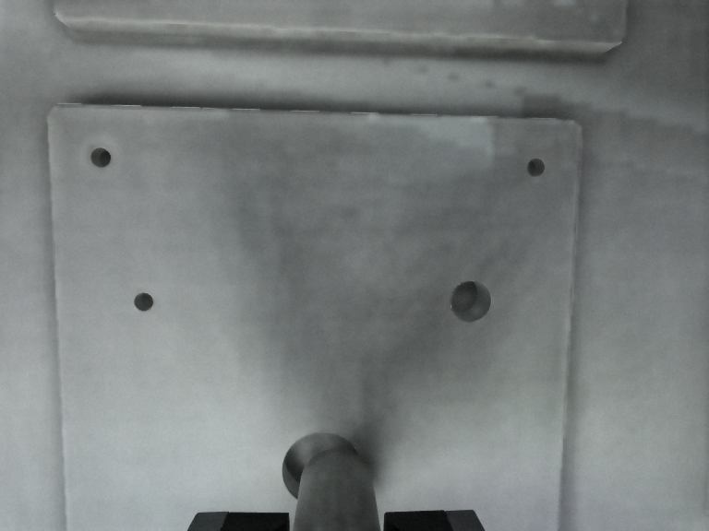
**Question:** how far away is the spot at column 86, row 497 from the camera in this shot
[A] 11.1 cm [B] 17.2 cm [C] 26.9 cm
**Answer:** A

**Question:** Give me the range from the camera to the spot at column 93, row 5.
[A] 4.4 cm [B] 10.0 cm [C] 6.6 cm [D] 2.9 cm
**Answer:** B

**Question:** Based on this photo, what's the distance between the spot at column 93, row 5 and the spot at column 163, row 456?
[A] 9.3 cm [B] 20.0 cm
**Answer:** A

